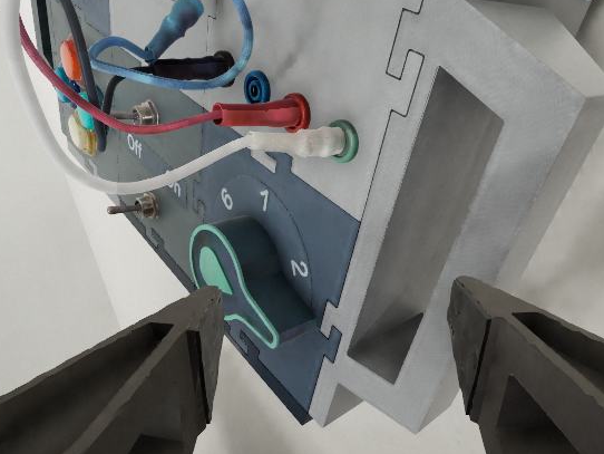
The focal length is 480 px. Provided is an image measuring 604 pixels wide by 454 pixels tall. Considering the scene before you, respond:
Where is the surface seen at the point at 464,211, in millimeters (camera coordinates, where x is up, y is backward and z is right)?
(6, -180, 61)

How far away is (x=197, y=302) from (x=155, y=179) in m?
0.04

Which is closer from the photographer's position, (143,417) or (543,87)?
(143,417)

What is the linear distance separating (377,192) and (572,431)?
0.10m

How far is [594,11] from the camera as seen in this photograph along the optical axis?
16.8cm

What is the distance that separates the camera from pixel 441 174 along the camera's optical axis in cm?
15.4

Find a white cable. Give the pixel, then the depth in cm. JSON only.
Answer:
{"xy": [38, 118], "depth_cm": 9.4}

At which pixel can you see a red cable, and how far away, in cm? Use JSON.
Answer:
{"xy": [47, 74], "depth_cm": 12.3}

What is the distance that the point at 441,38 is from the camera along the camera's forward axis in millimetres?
121

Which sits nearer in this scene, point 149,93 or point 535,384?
point 535,384

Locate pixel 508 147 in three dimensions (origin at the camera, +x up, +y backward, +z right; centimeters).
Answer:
(1.9, -11.3, 4.9)

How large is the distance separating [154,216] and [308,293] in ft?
0.44

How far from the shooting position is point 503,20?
4.50 inches

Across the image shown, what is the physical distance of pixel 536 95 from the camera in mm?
106

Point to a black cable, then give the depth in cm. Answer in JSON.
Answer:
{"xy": [76, 28], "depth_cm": 12.3}

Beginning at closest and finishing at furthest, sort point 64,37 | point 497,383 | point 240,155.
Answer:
point 497,383 < point 240,155 < point 64,37

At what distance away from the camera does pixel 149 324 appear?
82 mm

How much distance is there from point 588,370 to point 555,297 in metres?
0.15

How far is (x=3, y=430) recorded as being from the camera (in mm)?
57

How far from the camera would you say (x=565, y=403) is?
59 millimetres
